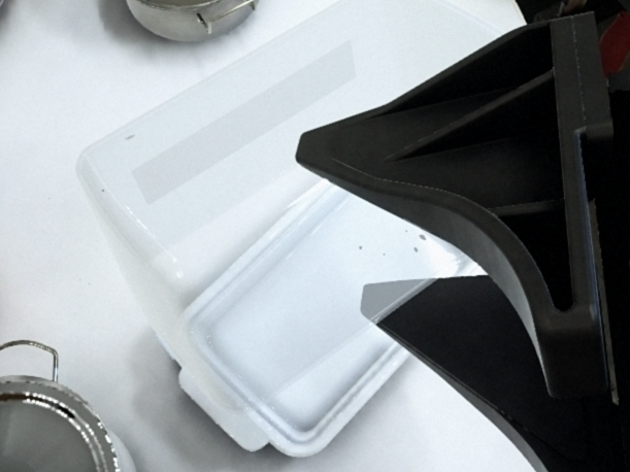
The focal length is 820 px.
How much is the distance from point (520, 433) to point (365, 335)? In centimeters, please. About 20.9 cm, straight-line.
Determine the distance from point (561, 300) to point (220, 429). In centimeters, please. Around 29.0 cm.
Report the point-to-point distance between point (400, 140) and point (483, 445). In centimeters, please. It's about 24.5 cm.
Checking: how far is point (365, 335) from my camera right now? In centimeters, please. Around 43.5 cm.
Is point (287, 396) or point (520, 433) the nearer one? The closer one is point (520, 433).
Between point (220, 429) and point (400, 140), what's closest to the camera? Point (400, 140), I think.
